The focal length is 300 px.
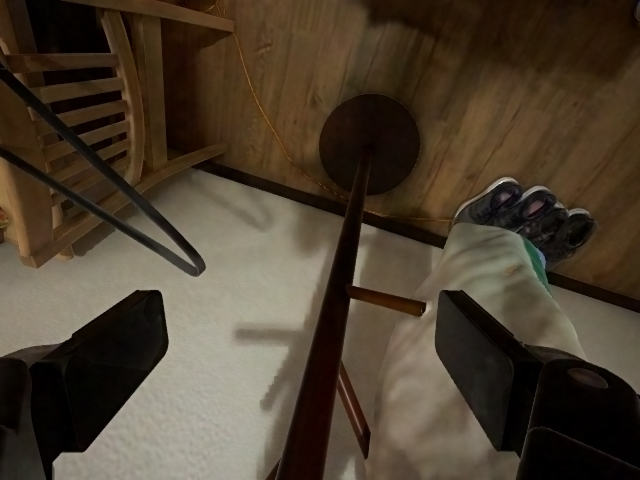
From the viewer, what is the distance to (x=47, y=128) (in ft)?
1.664

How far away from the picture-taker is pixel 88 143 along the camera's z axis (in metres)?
0.606

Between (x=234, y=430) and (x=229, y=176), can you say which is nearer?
(x=234, y=430)

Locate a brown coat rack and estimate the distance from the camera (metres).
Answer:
(360, 165), 0.947 metres

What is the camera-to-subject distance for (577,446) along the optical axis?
32 millimetres

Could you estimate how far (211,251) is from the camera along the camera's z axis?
86.5 centimetres

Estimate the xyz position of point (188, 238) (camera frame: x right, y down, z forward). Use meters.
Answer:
(-0.394, -0.004, 0.887)

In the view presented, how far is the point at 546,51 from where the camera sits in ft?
3.057

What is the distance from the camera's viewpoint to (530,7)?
0.888 metres

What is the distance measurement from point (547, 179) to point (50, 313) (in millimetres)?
1541

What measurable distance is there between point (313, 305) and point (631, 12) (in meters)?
1.236

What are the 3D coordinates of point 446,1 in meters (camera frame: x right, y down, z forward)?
(0.392, -0.738, 0.917)

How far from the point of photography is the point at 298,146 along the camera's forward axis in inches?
48.72

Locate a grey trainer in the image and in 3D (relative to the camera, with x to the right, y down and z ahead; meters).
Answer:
[511, 193], at (0.738, -0.179, 1.141)

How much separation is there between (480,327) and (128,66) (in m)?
0.868

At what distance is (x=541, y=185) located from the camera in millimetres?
1133

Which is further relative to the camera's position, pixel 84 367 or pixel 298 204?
pixel 298 204

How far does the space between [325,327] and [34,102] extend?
16.66 inches
